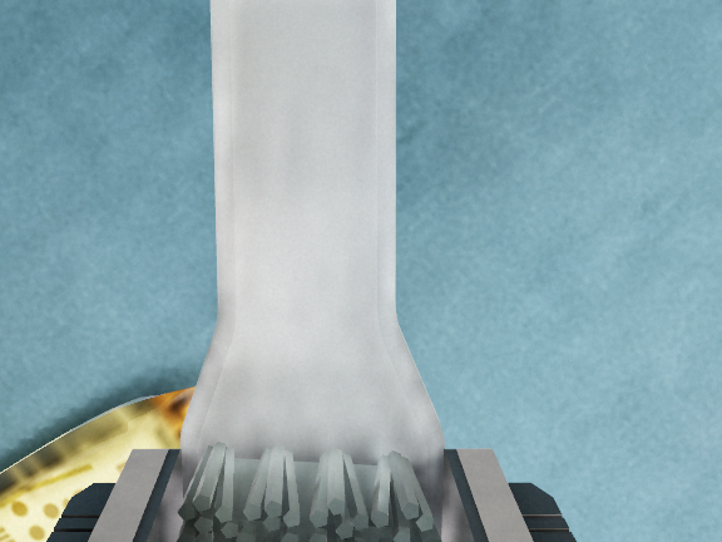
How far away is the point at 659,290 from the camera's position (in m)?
0.29

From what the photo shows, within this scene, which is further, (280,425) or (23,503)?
(23,503)

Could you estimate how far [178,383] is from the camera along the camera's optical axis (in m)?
0.29

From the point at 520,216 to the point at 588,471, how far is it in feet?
0.24

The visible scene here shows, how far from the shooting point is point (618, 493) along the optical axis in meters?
0.30

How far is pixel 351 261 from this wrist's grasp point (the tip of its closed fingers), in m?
0.04

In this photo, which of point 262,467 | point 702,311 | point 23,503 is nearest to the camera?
point 262,467

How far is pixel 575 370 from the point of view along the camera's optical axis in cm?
29.5

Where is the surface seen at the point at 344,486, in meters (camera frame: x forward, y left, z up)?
(0.136, 0.002, -0.027)

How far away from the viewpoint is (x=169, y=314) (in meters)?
0.29

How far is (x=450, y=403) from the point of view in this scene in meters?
0.29

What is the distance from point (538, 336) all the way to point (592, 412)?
0.085 ft

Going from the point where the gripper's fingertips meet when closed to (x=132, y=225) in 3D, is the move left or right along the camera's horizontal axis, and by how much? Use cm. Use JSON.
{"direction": "left", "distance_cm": 5.2}

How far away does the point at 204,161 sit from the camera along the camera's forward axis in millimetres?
280

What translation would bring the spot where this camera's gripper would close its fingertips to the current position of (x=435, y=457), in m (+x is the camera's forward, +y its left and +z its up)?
(0.001, -0.017, 0.010)

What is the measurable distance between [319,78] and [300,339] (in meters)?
0.04

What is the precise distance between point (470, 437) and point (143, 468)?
0.17 m

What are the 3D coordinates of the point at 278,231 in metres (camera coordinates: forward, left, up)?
(0.145, 0.011, 0.005)

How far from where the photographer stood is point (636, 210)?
0.29 m

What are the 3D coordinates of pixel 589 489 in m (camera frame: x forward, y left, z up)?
(0.302, -0.062, -0.059)

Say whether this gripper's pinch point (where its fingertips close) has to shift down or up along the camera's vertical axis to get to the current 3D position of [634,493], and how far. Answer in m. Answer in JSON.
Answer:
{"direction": "down", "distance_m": 0.025}

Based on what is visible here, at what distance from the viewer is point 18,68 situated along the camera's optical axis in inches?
10.77

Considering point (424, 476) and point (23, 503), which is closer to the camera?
point (424, 476)

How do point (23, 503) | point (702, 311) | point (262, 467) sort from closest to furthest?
1. point (262, 467)
2. point (23, 503)
3. point (702, 311)

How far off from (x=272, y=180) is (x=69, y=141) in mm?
149

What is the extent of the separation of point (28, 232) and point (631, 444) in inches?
6.65

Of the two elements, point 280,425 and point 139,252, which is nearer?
point 280,425
